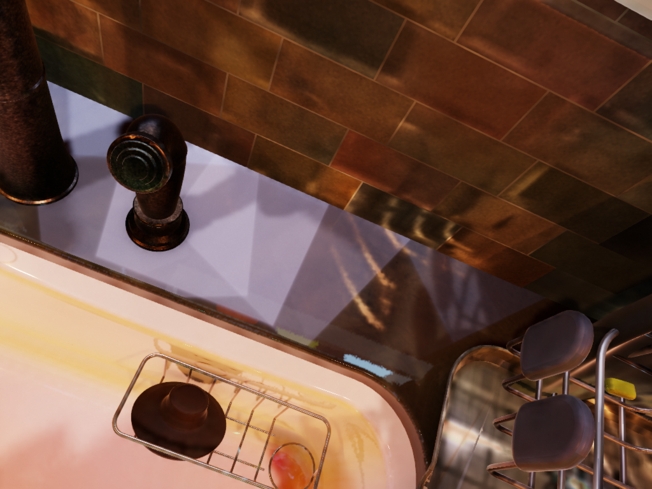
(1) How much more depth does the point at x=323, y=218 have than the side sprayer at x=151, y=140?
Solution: 7.1 inches
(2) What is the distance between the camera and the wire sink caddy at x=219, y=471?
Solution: 14.4 inches
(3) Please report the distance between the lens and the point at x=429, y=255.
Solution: 17.3 inches
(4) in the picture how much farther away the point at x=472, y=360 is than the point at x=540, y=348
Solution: 3.4 inches
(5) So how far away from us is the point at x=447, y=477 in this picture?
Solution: 13.3 inches
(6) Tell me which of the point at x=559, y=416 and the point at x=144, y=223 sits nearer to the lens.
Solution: the point at x=559, y=416
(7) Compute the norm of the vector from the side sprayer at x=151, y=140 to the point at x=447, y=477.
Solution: 12.0 inches
